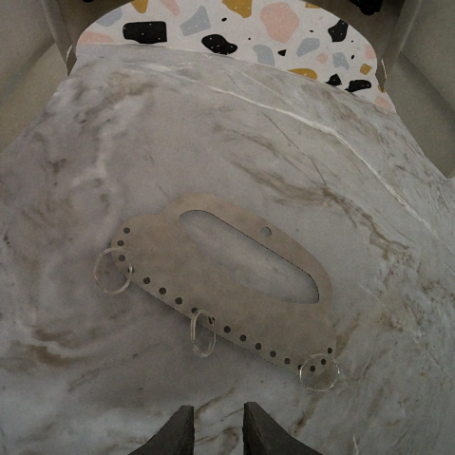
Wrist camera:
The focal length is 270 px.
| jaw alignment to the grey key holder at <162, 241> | 3.0 cm to the left and 5.3 cm up |
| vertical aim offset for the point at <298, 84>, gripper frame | 23.7 cm up |
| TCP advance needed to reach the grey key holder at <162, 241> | 7.8 cm |
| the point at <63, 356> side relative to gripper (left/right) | left |
